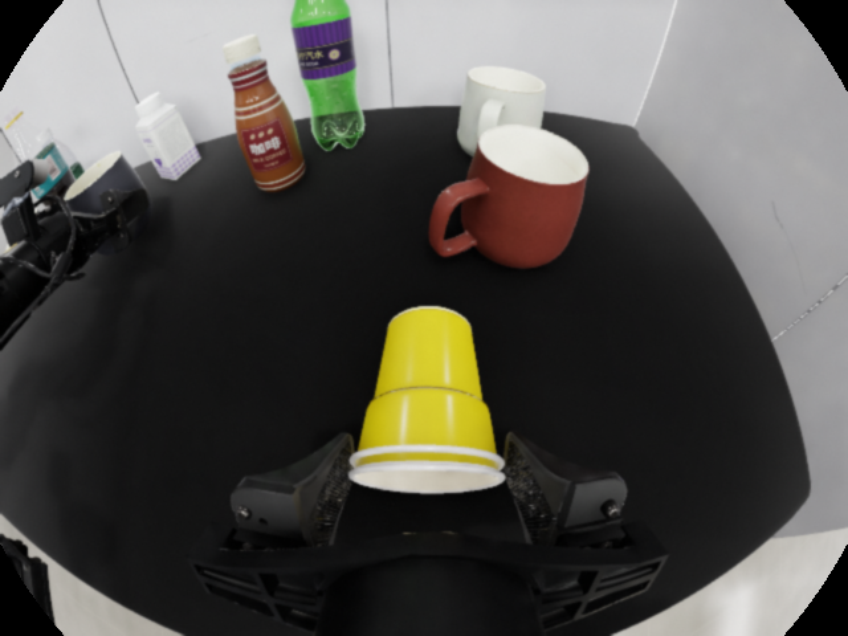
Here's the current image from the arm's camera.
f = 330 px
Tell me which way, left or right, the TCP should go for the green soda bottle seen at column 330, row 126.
Left.
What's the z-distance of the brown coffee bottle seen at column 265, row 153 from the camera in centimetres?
26.0 centimeters.
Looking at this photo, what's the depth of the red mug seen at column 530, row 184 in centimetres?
18.1 centimeters.
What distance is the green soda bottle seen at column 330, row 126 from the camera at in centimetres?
31.2 centimeters.
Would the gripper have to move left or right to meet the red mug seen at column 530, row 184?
Right.
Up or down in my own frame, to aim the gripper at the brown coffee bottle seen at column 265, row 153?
Up.
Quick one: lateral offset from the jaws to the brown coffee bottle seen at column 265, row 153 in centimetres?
Left: 15.0 centimeters.
